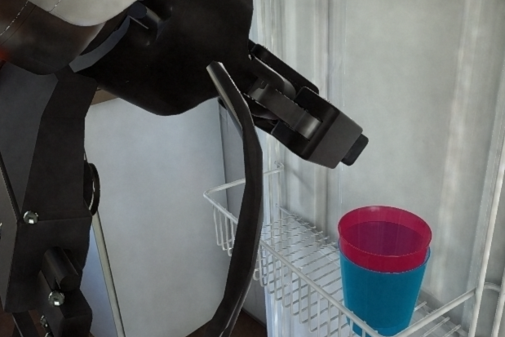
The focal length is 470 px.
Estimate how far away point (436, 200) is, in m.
0.426
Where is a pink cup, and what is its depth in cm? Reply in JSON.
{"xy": [365, 246], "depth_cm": 43.7}
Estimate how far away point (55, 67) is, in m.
0.164
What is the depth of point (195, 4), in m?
0.177
